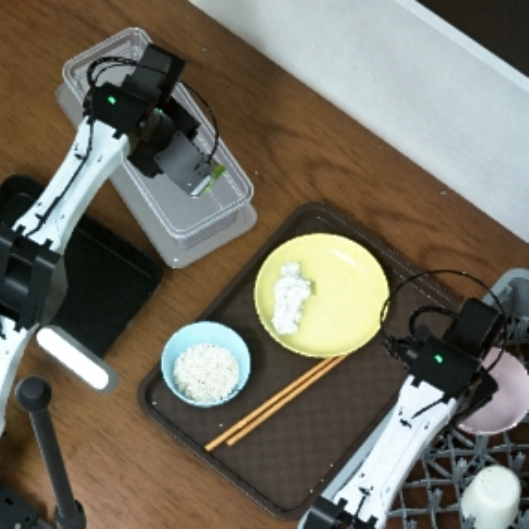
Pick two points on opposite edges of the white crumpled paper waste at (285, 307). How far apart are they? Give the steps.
Real span ≈ 9.8 cm
Edges: (277, 330), (300, 268)
Apparent span = √((300 - 277)² + (330 - 268)²) = 66 px
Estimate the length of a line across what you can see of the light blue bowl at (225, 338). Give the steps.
Real span ≈ 11.5 cm
Edges: (176, 334), (235, 393)
Apparent span = √((235 - 176)² + (393 - 334)²) = 83 px
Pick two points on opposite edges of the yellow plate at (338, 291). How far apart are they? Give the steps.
Real span ≈ 17.7 cm
Edges: (322, 233), (322, 355)
Apparent span = 355 - 233 = 122 px
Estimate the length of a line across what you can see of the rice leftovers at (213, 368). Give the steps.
Real span ≈ 8.7 cm
Edges: (176, 383), (235, 361)
Apparent span = √((235 - 176)² + (383 - 361)²) = 63 px
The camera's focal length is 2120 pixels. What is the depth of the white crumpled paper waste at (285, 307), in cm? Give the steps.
Distance from the camera = focal length · real span / apparent span = 2120 · 9.8 / 66 = 314.8 cm
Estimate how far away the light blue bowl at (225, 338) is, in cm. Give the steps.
Distance from the camera = focal length · real span / apparent span = 2120 · 11.5 / 83 = 293.7 cm
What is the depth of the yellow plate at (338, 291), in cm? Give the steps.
Distance from the camera = focal length · real span / apparent span = 2120 · 17.7 / 122 = 307.6 cm
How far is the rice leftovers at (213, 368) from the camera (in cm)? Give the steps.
Distance from the camera = focal length · real span / apparent span = 2120 · 8.7 / 63 = 292.8 cm
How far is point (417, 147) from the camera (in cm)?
301.2
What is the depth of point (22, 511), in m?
2.85
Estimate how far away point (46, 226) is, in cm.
258.3
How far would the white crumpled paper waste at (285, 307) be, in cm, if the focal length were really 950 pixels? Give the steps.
Distance from the camera = focal length · real span / apparent span = 950 · 9.8 / 66 = 141.1 cm
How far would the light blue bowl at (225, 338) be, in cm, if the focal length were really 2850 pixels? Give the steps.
Distance from the camera = focal length · real span / apparent span = 2850 · 11.5 / 83 = 394.9 cm
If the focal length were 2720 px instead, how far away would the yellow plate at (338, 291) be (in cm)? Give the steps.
Distance from the camera = focal length · real span / apparent span = 2720 · 17.7 / 122 = 394.6 cm
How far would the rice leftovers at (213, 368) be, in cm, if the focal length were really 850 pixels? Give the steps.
Distance from the camera = focal length · real span / apparent span = 850 · 8.7 / 63 = 117.4 cm
